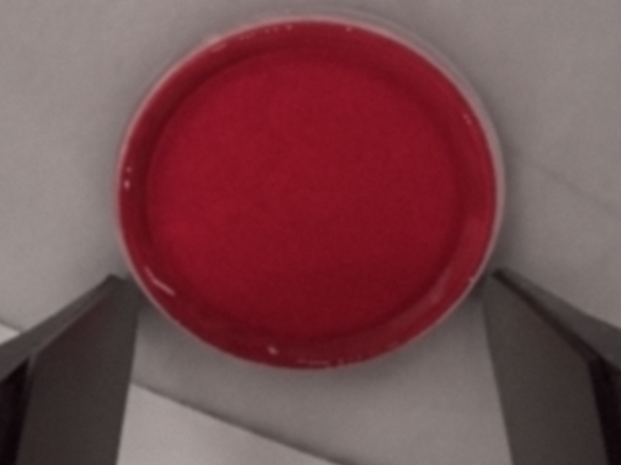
In the depth comparison of the point at (329, 425) and the point at (295, 341), the closer one is the point at (295, 341).
The point at (559, 48) appears at a camera distance of 13.0 centimetres.
Looking through the camera, the point at (137, 235) is about 13.2 centimetres away.
The point at (41, 286) lies at roughly 15.4 centimetres from the camera.
Straight-line distance, the point at (559, 48) to the point at (295, 341): 8.7 centimetres.
From where the picture was taken, the point at (270, 417) is about 17.4 centimetres away.
